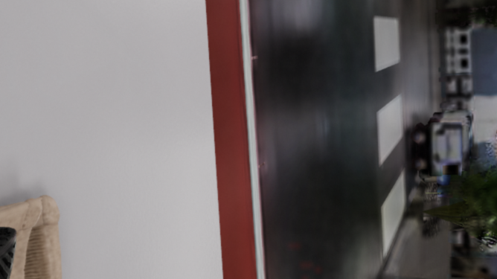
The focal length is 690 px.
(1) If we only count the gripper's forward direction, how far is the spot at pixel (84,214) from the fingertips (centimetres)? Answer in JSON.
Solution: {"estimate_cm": 23.3}
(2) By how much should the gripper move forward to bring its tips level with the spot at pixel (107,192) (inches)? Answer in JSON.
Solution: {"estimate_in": 10.3}
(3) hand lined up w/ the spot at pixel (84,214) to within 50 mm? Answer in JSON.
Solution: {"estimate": false}
